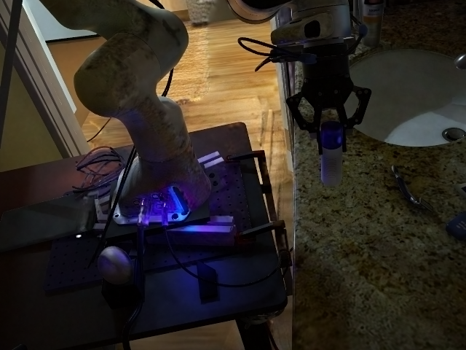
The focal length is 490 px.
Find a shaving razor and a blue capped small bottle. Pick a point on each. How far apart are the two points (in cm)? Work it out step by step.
Shaving razor: pixel (429, 206), depth ≈ 86.3 cm
Blue capped small bottle: pixel (329, 164), depth ≈ 82.2 cm
Gap in the image plane ≈ 19.8 cm
Depth gap = 86.3 − 82.2 = 4.1 cm
Distance = √(gap in the image plane² + depth gap²) = √(19.8² + 4.1²) = 20.2 cm
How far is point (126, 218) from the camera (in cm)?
104.7
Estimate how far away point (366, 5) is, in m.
1.24
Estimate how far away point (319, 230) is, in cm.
88.4
